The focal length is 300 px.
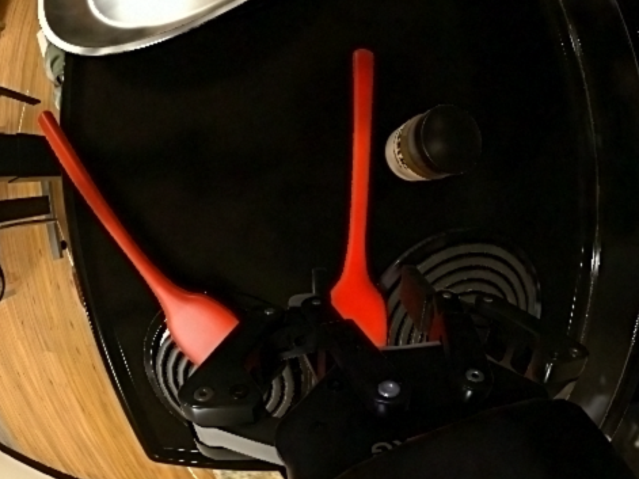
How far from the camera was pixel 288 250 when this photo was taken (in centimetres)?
24.8

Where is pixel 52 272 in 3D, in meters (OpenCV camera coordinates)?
(-1.378, 0.155, 1.139)

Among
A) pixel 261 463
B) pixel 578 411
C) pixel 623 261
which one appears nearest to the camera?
pixel 578 411

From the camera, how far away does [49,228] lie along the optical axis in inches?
40.01

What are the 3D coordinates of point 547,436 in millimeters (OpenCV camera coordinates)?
(34, 28, 29)

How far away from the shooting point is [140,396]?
0.876 ft

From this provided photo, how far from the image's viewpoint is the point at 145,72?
21.7 centimetres

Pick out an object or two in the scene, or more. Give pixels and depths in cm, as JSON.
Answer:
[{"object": "red spatula", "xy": [353, 282], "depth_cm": 23.9}, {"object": "coil", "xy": [531, 310], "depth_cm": 25.4}, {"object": "small spice jar", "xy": [398, 144], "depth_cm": 19.0}, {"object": "red utensil", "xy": [197, 330], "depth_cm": 23.3}]

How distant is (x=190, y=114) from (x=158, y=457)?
0.395 m

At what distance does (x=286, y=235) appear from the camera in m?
0.246

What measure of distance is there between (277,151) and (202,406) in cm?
20.3

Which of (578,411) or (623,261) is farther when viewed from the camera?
(623,261)

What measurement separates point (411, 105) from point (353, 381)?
0.228 meters

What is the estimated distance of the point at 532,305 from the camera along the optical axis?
0.254 meters

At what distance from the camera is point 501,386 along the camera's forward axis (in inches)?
2.85

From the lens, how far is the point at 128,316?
0.826ft

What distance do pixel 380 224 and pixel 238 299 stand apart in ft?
0.442
